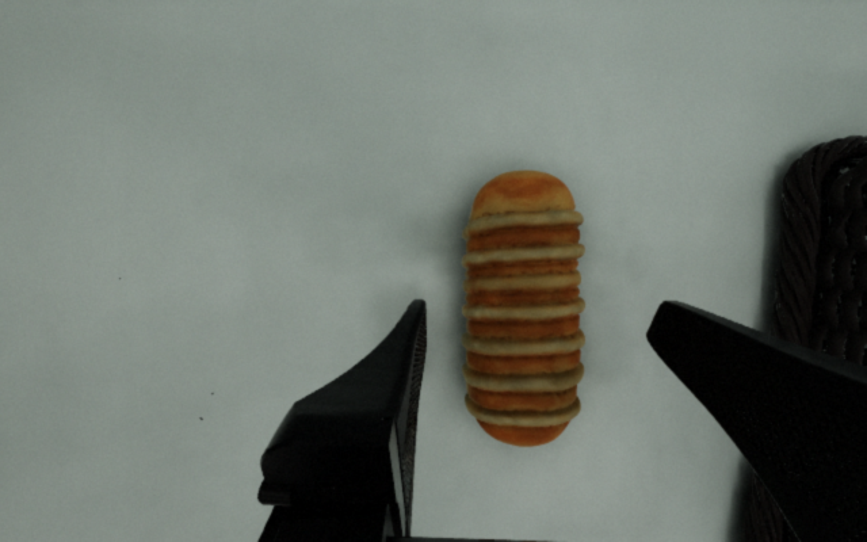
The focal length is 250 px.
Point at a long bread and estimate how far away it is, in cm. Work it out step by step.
Location: (523, 229)
Endpoints: (522, 170), (522, 446)
Span in the image = 446 - 170 = 276 px
True span ≈ 13.9 cm
Depth = focal length × true span / span in the image = 250 × 13.9 / 276 = 12.6 cm
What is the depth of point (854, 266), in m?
0.128
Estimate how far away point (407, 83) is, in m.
0.161
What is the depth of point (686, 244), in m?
0.155
